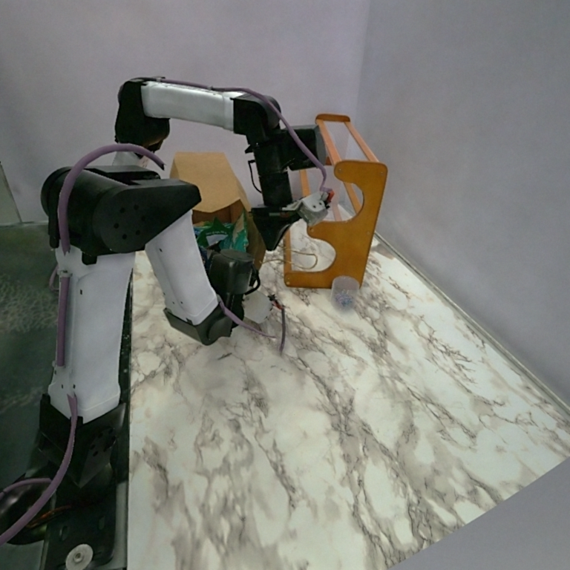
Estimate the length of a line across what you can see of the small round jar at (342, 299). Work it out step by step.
True size ≈ 5.7 cm
Edges: (330, 297), (355, 301)
Apparent size = sqrt((355 - 330)^2 + (301 - 297)^2) = 25 px
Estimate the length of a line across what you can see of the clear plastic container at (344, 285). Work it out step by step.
True size ≈ 5.9 cm
Edges: (332, 285), (359, 285)
Apparent size = 359 - 332 = 27 px
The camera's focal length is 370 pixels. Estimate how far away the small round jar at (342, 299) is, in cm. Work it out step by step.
Depth = focal length * true size / apparent size = 370 * 5.7 / 25 = 84.4 cm
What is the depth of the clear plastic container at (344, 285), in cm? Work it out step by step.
Depth = focal length * true size / apparent size = 370 * 5.9 / 27 = 80.9 cm
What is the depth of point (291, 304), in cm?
84.9
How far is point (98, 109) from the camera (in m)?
1.022
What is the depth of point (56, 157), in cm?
105.8
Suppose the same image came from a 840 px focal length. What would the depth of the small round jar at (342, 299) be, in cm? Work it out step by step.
Depth = focal length * true size / apparent size = 840 * 5.7 / 25 = 191.5 cm
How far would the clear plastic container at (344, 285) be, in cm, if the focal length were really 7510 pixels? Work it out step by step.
Depth = focal length * true size / apparent size = 7510 * 5.9 / 27 = 1641.1 cm
